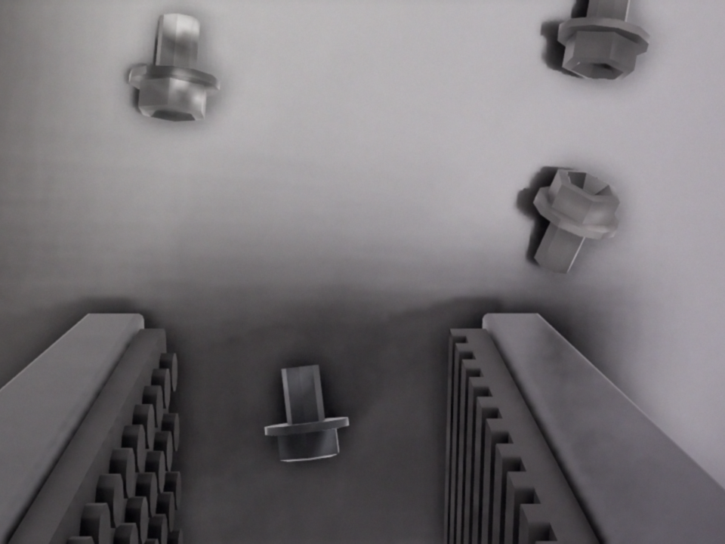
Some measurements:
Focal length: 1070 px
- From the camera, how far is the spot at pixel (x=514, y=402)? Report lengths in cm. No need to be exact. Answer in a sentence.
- Relative to the camera, the spot at pixel (x=514, y=402) sits at a depth of 7cm.
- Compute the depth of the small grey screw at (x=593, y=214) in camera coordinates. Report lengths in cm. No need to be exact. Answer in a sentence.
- The camera's distance to the small grey screw at (x=593, y=214) comes out to 9cm.
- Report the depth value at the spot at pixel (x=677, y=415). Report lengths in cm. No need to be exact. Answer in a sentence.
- The estimated depth of the spot at pixel (x=677, y=415) from the camera is 10cm.
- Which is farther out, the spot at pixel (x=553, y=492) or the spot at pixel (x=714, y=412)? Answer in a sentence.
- Of the spot at pixel (x=553, y=492) and the spot at pixel (x=714, y=412), the more remote from the camera is the spot at pixel (x=714, y=412).
